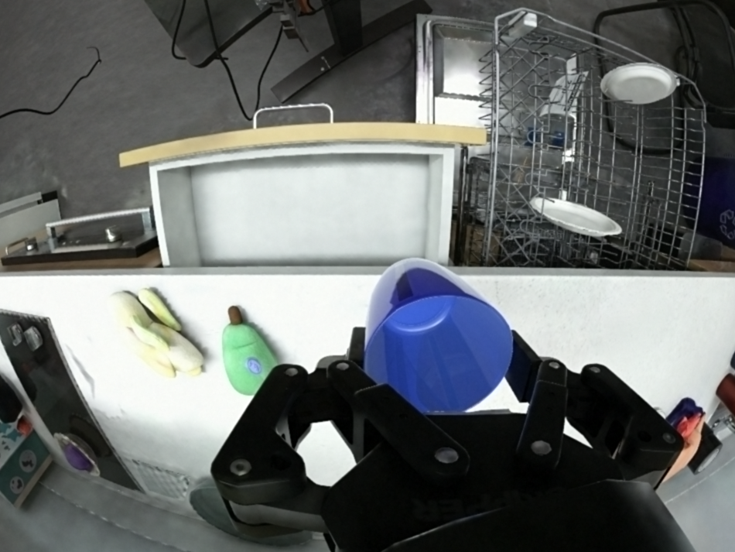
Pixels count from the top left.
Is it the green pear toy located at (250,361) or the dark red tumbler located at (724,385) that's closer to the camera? The green pear toy
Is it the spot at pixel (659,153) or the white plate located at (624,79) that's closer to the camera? The white plate located at (624,79)
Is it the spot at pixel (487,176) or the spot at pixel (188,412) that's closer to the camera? The spot at pixel (188,412)
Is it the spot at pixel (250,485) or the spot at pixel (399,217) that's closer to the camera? The spot at pixel (250,485)
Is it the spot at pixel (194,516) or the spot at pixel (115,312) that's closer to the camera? The spot at pixel (115,312)
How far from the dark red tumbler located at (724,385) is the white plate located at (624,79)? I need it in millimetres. ~746 mm
